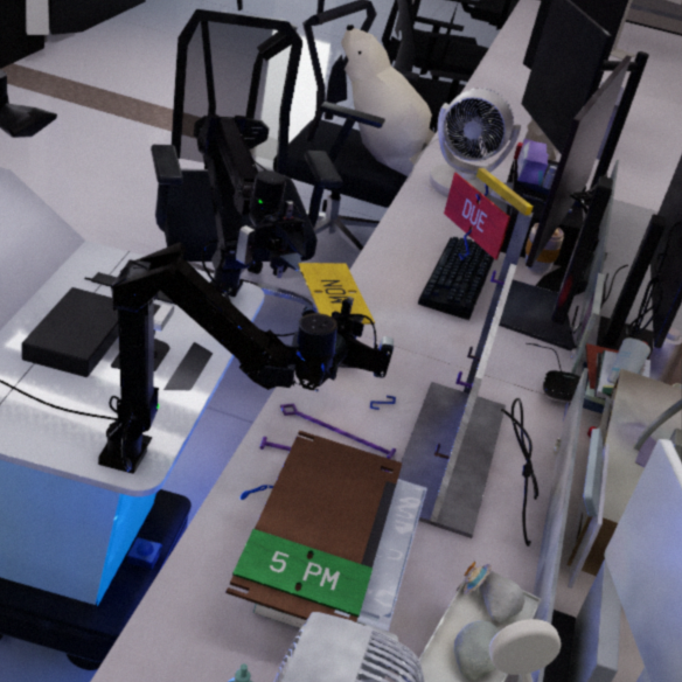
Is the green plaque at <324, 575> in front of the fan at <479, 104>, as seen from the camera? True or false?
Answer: true
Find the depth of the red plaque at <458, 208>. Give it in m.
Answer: 1.97
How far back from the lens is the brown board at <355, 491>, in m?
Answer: 1.58
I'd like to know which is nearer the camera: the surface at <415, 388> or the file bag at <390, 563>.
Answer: file bag at <390, 563>
